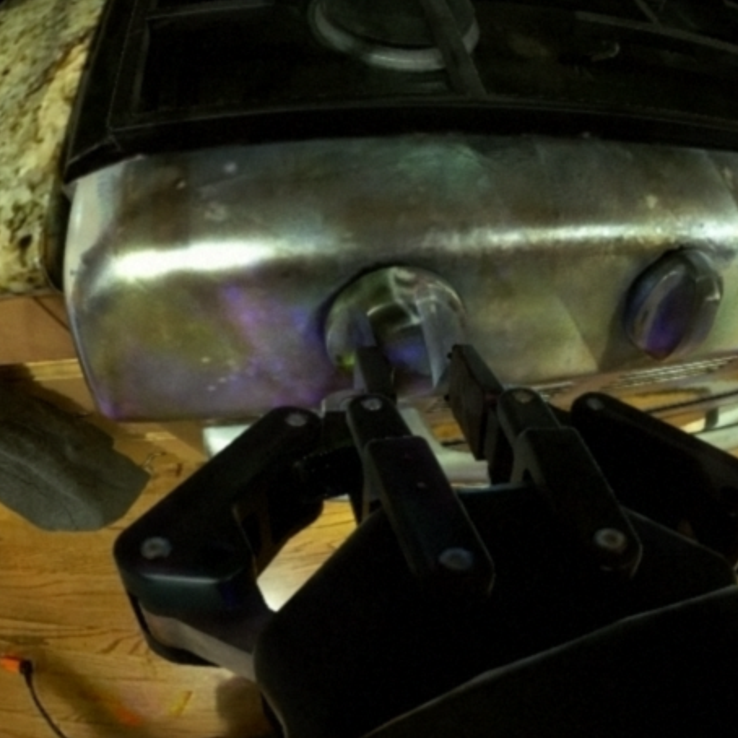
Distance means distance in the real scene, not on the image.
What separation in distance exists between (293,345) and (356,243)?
43mm

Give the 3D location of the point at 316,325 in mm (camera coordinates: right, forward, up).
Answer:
(-18, 182, 15)

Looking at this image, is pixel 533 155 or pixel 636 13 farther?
pixel 636 13

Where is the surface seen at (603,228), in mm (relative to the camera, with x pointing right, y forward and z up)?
(90, 182, 52)

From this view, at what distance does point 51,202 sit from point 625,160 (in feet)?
0.784

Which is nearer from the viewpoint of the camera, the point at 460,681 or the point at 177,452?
the point at 460,681

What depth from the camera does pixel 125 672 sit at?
90.8cm

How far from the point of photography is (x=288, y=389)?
7.84 inches

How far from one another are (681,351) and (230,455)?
0.189 metres

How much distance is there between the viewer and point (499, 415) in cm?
12.8

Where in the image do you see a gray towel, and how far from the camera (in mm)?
(18,428), 375 mm

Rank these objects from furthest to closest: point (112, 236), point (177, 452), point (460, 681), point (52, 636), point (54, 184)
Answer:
point (52, 636), point (177, 452), point (54, 184), point (112, 236), point (460, 681)

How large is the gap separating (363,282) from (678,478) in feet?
0.368

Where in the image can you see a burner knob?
(664, 311)

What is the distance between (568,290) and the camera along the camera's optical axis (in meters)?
0.191

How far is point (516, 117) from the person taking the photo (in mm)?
185

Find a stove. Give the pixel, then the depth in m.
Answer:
(135, 134), 0.165 m

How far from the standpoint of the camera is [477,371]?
148 millimetres

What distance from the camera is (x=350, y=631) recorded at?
68 mm

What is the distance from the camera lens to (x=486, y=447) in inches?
5.53
